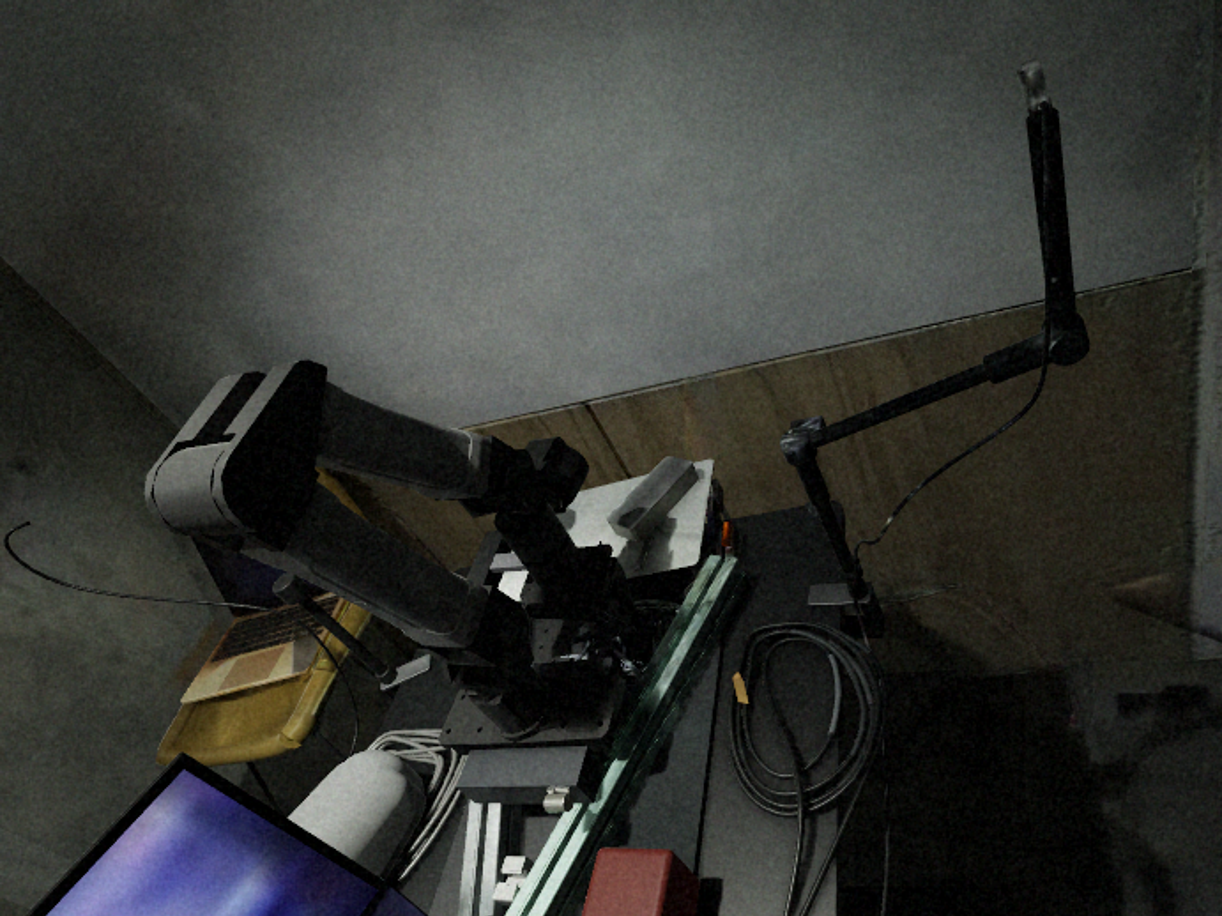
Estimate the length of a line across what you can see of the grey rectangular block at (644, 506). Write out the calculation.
Actual span ≈ 13.5 cm
Edge pixels: (617, 534), (691, 460)
Span in pixels = √((691 − 617)² + (534 − 460)²) = 105 px
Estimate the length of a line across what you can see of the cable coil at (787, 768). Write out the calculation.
Actual span ≈ 14.1 cm
Edge pixels: (726, 749), (862, 792)
Span in pixels = √((862 − 726)² + (792 − 749)²) = 143 px
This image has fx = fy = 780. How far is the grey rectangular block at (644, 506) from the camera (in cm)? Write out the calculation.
Distance from the camera = focal length × actual span ÷ span in pixels = 780 × 13.5 ÷ 105 = 100.3 cm
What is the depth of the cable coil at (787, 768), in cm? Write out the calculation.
Distance from the camera = focal length × actual span ÷ span in pixels = 780 × 14.1 ÷ 143 = 76.9 cm
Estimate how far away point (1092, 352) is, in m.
1.129
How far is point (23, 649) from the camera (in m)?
1.380
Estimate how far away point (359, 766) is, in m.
0.835
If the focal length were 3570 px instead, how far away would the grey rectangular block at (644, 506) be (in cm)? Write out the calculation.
Distance from the camera = focal length × actual span ÷ span in pixels = 3570 × 13.5 ÷ 105 = 459.0 cm
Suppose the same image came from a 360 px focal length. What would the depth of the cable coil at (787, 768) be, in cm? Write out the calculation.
Distance from the camera = focal length × actual span ÷ span in pixels = 360 × 14.1 ÷ 143 = 35.5 cm
